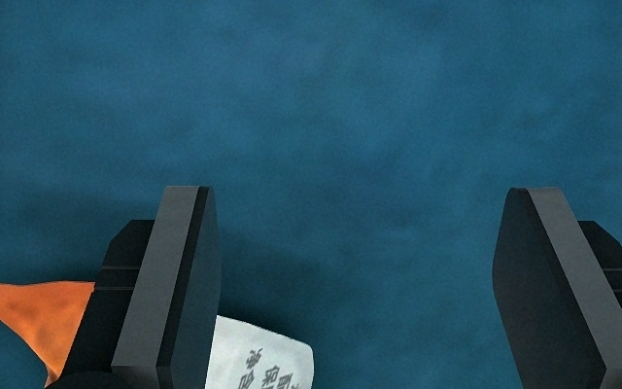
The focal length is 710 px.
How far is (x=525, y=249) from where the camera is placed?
0.10 metres

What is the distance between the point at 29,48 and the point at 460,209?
0.13 metres

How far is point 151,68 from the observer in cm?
17.9

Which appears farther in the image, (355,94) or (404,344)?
(404,344)

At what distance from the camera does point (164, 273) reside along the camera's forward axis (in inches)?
3.56

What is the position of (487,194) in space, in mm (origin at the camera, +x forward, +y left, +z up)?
(217, -54, 0)

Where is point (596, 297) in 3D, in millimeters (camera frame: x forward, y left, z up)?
(87, -35, -13)

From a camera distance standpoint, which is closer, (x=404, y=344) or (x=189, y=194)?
(x=189, y=194)

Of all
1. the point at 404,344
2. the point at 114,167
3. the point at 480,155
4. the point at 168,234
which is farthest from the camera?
the point at 404,344

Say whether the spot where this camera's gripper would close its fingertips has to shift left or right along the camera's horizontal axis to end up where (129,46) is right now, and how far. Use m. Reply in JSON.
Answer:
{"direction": "left", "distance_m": 0.053}

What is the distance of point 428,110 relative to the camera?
0.20 m

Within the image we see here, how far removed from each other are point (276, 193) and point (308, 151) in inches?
0.62

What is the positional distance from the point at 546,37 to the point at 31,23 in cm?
13.5

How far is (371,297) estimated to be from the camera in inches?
8.98

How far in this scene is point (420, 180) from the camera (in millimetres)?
211

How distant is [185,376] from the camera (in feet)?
0.29

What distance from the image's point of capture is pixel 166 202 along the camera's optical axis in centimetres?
10.2

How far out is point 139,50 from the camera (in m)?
0.18

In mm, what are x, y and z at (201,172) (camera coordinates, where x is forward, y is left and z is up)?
(196, 30, 6)

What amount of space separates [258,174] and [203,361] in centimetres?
10.2

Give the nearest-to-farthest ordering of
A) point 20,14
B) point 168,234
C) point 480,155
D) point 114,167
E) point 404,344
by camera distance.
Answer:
point 168,234, point 20,14, point 114,167, point 480,155, point 404,344

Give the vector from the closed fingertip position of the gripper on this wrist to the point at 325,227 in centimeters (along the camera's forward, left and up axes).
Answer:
(10.1, 0.4, -0.1)

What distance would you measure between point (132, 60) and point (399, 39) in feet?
0.23

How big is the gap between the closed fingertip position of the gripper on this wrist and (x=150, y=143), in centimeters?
9.6

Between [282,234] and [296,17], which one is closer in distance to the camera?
[296,17]

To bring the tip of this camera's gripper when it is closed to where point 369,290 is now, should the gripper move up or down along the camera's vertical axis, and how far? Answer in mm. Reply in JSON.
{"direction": "down", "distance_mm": 22}
